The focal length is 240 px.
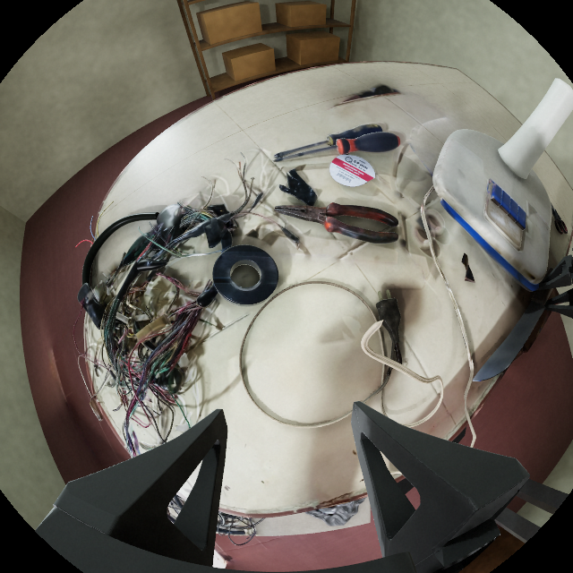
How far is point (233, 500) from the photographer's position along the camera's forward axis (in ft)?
0.710

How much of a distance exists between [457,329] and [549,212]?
338 mm

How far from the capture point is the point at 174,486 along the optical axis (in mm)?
43

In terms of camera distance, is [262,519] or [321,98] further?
[262,519]

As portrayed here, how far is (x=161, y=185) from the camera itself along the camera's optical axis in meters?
0.343

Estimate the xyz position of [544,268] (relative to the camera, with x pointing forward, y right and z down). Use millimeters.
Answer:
(221, 402, -29)

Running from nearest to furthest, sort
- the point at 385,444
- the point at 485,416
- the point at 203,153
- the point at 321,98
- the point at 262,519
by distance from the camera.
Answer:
the point at 385,444 → the point at 203,153 → the point at 321,98 → the point at 262,519 → the point at 485,416

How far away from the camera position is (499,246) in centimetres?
24.1

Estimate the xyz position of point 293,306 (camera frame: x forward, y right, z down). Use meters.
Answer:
(0.281, 0.008, 0.023)

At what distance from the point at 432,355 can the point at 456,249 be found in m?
0.160

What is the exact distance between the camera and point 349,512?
40.9 cm

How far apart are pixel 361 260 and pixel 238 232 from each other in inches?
6.41

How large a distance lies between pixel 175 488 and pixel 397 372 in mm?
270

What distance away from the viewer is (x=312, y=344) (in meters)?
0.268

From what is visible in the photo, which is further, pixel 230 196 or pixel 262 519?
pixel 262 519

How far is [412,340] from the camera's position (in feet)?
0.862

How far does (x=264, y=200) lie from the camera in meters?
0.322

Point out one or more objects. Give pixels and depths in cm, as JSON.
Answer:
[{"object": "multicoloured wiring harness", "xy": [167, 230], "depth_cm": 29.2}, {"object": "large kitchen knife", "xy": [498, 357], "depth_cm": 22.8}, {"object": "black electrical tape roll", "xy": [267, 286], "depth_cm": 26.9}, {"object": "beige power cable", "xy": [379, 358], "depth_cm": 15.1}]
